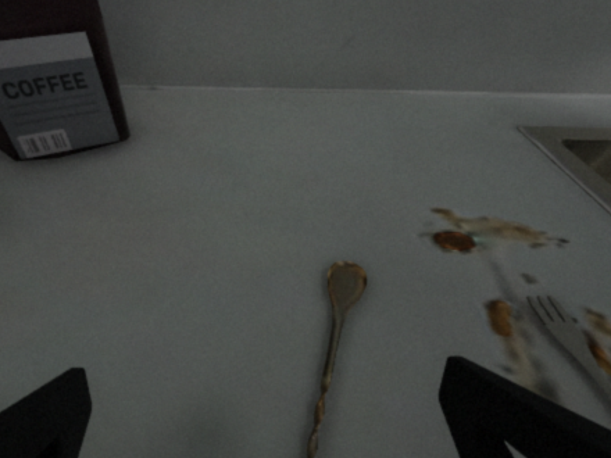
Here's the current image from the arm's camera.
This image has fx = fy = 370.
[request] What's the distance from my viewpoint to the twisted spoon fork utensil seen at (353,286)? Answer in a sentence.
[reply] The twisted spoon fork utensil seen at (353,286) sits about 21.1 centimetres away.
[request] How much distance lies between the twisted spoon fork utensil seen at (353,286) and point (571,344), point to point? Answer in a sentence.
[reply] My estimate is 10.4 centimetres.
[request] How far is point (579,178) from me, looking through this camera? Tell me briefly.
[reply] 32.6 centimetres or so.
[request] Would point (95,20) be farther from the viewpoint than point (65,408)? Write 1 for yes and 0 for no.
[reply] 1
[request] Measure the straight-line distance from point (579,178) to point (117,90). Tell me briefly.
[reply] approx 37.1 centimetres
